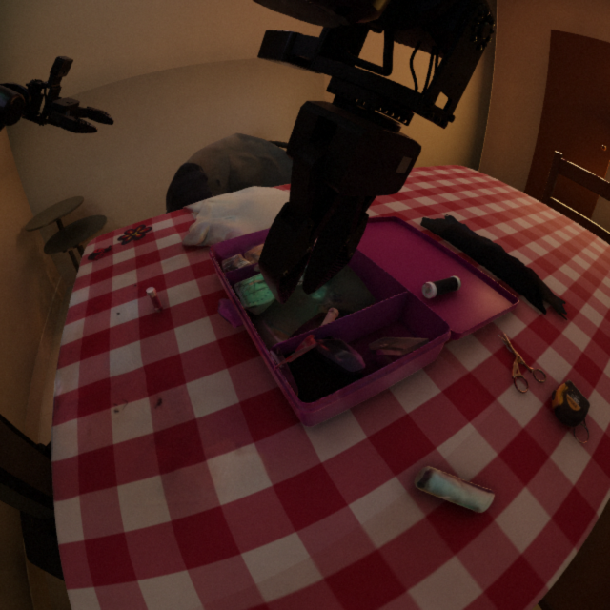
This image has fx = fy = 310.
Could you check if the thread spool at [428, 477] is closer to the camera than 40 cm?
Answer: Yes.
Need the farther of point [168, 331] and the faceted translucent packet at [343, 359] from the camera.
Answer: Point [168, 331].
The thread spool at [428, 477] to the black fabric at [520, 278], how far? Measure in centimeters.
Answer: 36 cm.
For this image, is the gold scissors at [514, 374] less than 50 cm away from the camera?
Answer: Yes.
